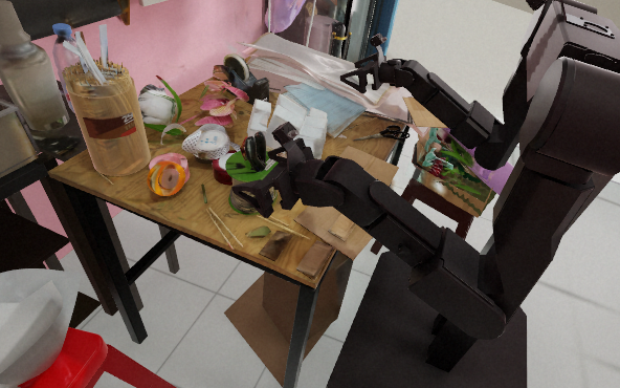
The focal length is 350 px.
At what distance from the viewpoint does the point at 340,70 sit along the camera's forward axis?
4.069 ft

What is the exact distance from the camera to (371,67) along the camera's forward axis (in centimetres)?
86.7

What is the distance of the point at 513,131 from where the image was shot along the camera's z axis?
30.77 inches

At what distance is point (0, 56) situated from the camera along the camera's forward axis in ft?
2.884

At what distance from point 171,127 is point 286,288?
611 mm

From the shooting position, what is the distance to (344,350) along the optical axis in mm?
1195

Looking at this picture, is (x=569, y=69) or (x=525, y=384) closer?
(x=569, y=69)

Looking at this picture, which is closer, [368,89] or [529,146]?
[529,146]

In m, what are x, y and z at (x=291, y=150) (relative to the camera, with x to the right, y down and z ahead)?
(-0.023, -0.075, 0.597)

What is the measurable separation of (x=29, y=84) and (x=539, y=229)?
106.7cm

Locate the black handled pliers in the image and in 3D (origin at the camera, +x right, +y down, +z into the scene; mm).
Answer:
(259, 152), at (-92, -91, 764)

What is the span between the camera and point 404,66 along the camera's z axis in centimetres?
84.3

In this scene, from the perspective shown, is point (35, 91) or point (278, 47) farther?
point (278, 47)

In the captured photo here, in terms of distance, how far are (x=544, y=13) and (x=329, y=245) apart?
0.641 m

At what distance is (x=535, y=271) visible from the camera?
0.473 metres

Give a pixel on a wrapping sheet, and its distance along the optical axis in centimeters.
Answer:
(271, 43), 126.8 centimeters

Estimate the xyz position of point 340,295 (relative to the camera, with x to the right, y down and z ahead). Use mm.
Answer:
(131, 352, 1357)

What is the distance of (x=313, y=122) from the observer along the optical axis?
939 mm

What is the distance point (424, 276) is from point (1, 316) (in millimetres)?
810
